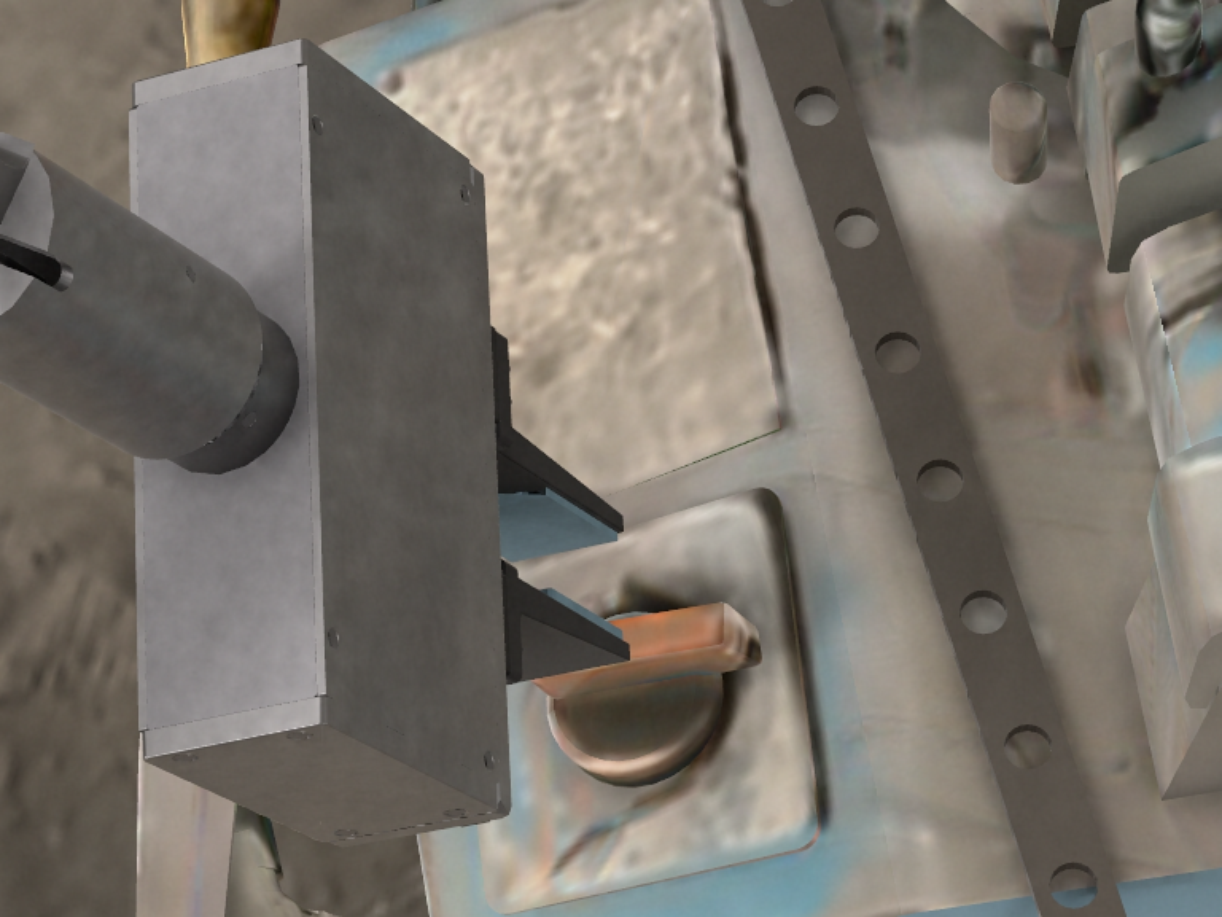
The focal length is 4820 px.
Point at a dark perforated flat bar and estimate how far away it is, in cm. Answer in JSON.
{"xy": [885, 306], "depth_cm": 118.9}
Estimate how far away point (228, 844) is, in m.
1.242
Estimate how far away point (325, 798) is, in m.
1.015
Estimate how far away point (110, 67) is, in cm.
222.0
